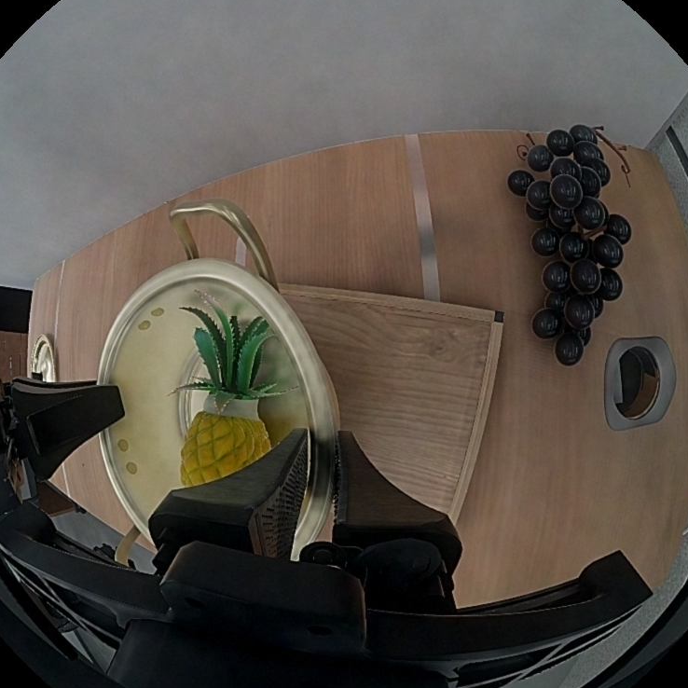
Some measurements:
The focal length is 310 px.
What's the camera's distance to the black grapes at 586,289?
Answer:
139 mm
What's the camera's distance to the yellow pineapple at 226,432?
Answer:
143 mm
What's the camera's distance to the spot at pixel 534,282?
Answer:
193 mm
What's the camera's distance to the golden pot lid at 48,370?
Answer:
376 mm
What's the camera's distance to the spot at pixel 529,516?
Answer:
179 mm
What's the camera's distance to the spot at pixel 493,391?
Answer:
197 mm
